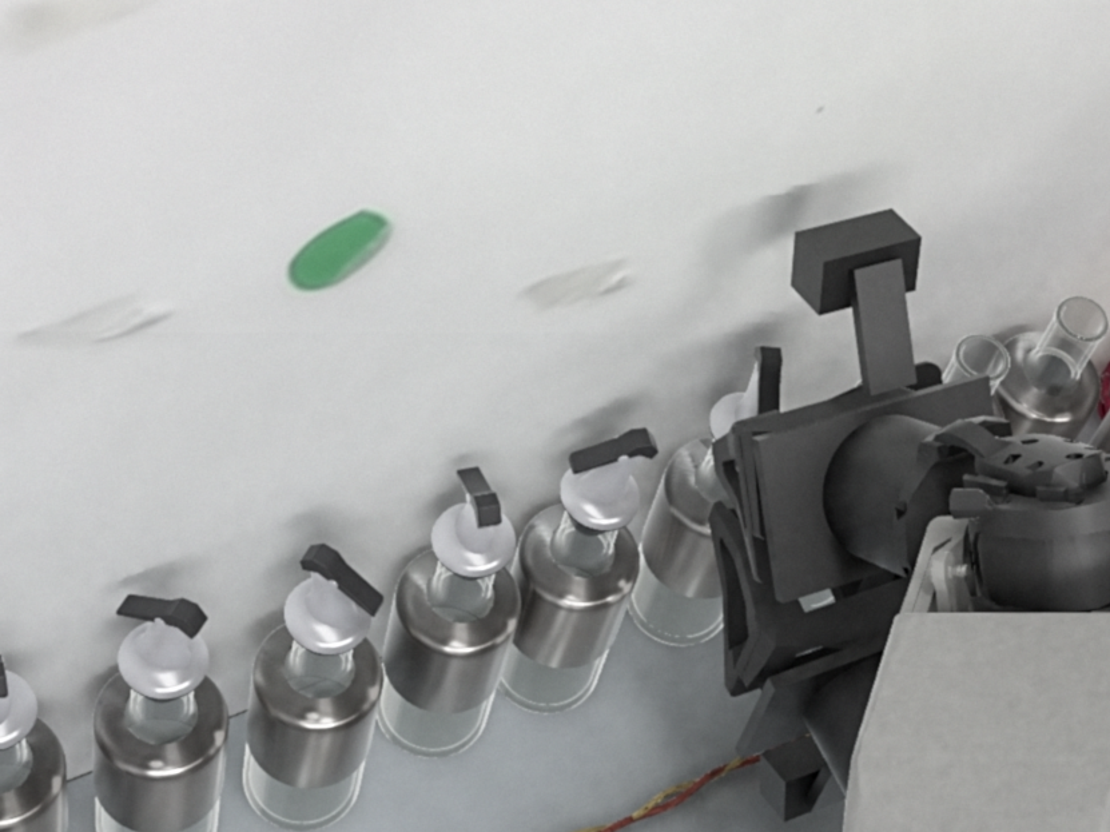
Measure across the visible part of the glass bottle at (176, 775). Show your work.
Physical size ≈ 5.2 cm
Endpoints: (93, 773), (224, 777)
Apparent size = √((224 − 93)² + (777 − 773)²) = 131 px
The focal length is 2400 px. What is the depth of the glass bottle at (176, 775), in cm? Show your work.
Distance = focal length × physical size / apparent size = 2400 × 5.2 / 131 = 95.3 cm
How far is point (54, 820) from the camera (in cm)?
94.5
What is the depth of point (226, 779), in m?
1.06
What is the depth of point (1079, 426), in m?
1.14
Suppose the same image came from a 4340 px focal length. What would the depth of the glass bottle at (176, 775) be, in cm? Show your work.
Distance = focal length × physical size / apparent size = 4340 × 5.2 / 131 = 172.3 cm
